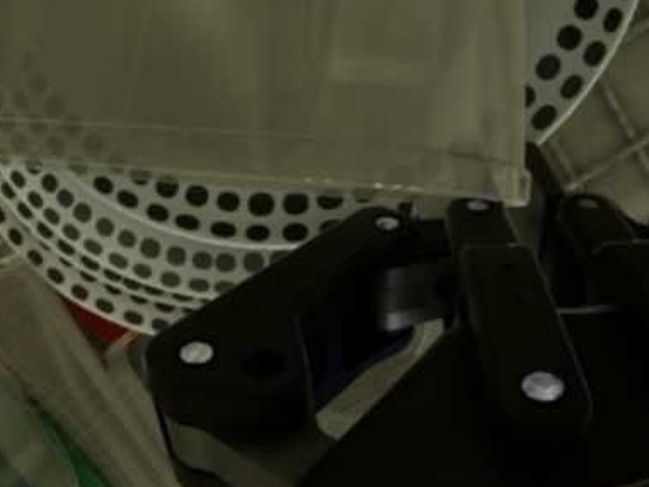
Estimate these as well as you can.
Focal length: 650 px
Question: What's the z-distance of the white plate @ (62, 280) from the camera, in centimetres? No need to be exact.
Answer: 26 centimetres

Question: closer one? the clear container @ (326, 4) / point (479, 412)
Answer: Point (479, 412)

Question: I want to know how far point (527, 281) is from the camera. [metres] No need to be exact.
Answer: 0.09 metres

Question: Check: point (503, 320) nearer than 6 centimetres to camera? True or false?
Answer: False

